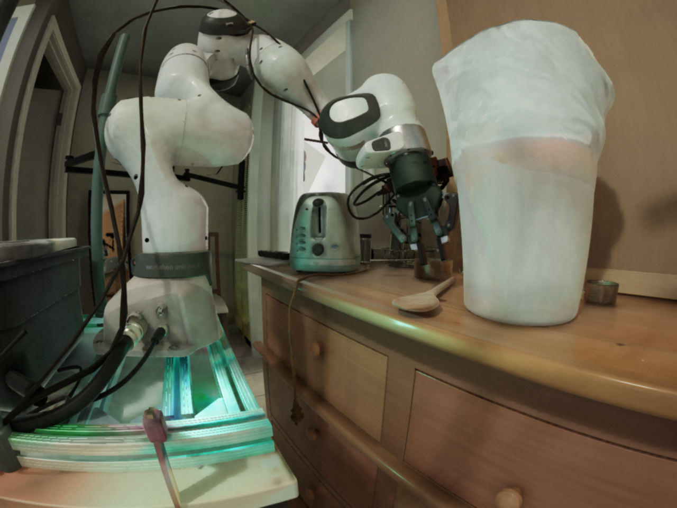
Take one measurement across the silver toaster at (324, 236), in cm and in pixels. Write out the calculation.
Physical size ≈ 17.8 cm
Opposite edges: (324, 271), (326, 192)
Apparent size = sqrt((326 - 324)^2 + (271 - 192)^2) = 79 px
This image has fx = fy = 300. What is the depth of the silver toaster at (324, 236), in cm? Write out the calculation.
Depth = focal length * physical size / apparent size = 300 * 17.8 / 79 = 67.6 cm
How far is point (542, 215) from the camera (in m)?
0.250
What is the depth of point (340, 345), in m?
0.546
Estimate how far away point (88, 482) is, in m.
0.152
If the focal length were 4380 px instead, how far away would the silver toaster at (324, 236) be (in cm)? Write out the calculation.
Depth = focal length * physical size / apparent size = 4380 * 17.8 / 79 = 986.9 cm
